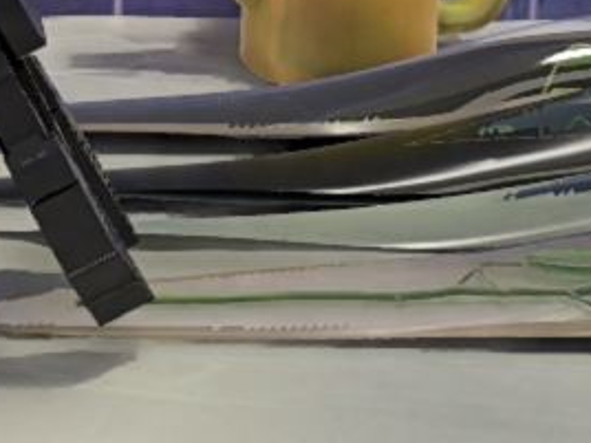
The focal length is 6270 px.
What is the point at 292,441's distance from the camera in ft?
8.713

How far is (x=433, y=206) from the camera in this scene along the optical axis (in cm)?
285.1

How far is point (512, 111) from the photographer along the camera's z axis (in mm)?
2928

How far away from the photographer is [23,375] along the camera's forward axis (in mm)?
2702

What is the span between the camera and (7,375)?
2701 millimetres

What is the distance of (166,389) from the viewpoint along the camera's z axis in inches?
106.21

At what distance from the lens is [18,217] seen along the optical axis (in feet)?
9.384

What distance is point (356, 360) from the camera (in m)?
2.736
